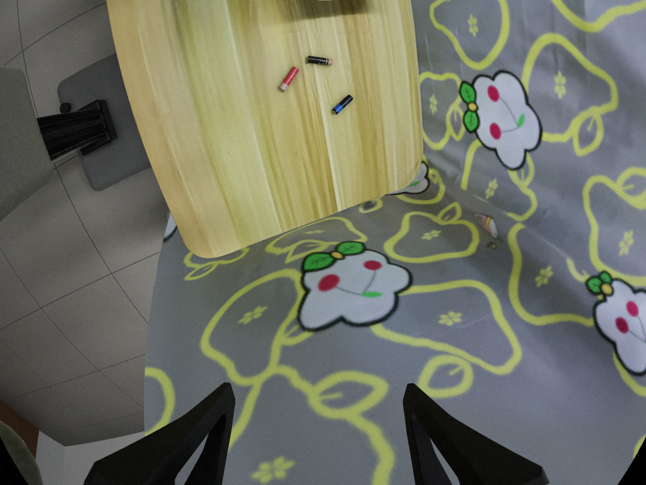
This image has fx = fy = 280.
Q1. Estimate the camera's range to the spot at <303, 164>. Give it in centimeters.
A1. around 55.6cm

Q2. Tell which is farther away: the spot at <228, 84> or the spot at <371, 74>.
A2. the spot at <371, 74>

Q3. Camera distance of the spot at <240, 151> in centimeters?
A3. around 49.2cm

Q4. Which has the larger distance to the camera, the spot at <96, 325> or the spot at <77, 261>?
A4. the spot at <96, 325>

